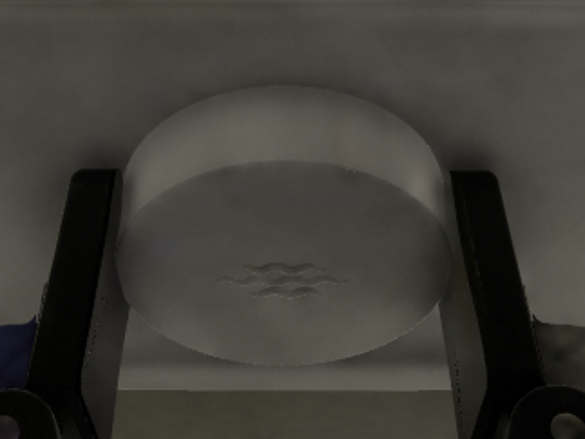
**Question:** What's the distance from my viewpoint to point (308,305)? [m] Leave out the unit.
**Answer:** 0.136

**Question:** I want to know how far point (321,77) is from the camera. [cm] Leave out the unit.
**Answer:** 11.8

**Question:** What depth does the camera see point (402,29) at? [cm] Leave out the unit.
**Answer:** 11.2

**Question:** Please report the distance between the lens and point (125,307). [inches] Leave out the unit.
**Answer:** 5.4

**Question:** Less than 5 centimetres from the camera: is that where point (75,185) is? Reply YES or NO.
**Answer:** NO

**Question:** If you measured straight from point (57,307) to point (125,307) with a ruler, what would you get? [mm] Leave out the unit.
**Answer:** 23

